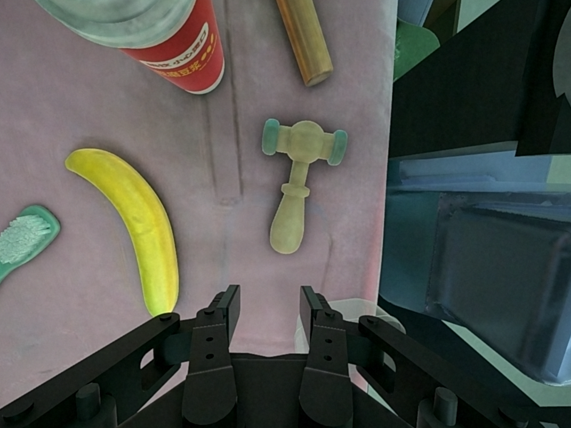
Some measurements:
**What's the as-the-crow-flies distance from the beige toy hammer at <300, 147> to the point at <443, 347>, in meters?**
0.489

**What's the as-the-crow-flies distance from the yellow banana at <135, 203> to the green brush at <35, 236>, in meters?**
0.127

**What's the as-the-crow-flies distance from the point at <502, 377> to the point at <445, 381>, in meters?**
0.481

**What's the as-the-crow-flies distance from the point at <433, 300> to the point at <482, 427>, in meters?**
0.455

